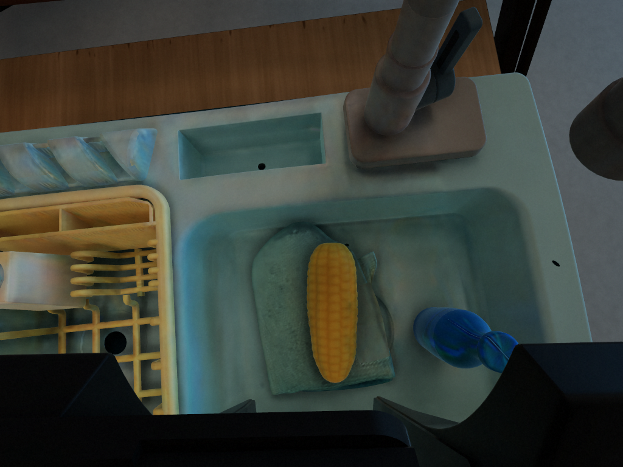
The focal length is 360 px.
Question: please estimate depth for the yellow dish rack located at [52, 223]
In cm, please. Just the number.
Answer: 23.6

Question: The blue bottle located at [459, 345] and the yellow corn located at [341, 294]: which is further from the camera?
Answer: yellow corn

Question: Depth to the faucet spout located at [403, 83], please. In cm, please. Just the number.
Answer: 16.7

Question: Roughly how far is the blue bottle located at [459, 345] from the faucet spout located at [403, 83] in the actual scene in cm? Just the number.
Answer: 13.5

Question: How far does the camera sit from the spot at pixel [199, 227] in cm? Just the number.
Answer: 22.9

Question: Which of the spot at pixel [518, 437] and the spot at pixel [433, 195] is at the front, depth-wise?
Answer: spot at pixel [518, 437]

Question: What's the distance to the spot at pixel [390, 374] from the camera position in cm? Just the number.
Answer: 24.9

